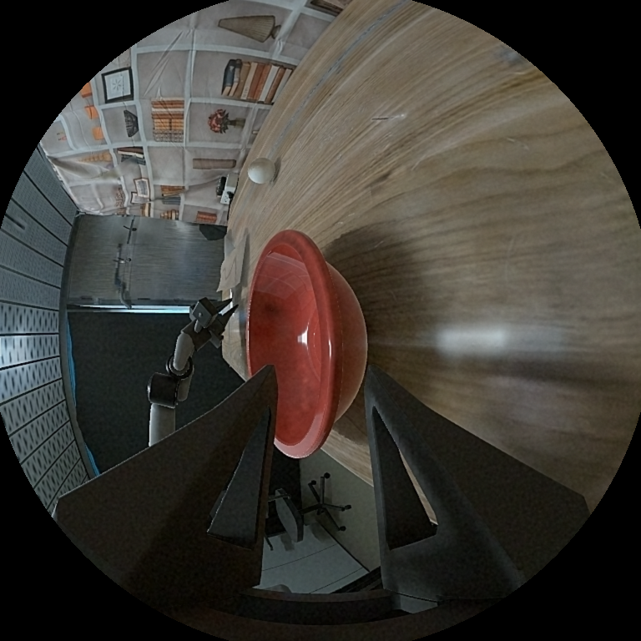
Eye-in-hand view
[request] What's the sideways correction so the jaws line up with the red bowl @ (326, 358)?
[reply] It's 0.2 centimeters right.
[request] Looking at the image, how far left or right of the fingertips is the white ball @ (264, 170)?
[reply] 9.1 centimeters left, more or less.
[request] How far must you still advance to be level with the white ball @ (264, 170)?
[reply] 33.3 centimeters forward.
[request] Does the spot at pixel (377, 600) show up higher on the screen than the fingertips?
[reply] No.
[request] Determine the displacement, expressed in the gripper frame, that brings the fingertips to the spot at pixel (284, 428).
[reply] The move is 2.9 centimeters left, 9.5 centimeters down and 3.9 centimeters forward.
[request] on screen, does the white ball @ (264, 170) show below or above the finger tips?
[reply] The white ball @ (264, 170) appears above the finger tips in the shot.
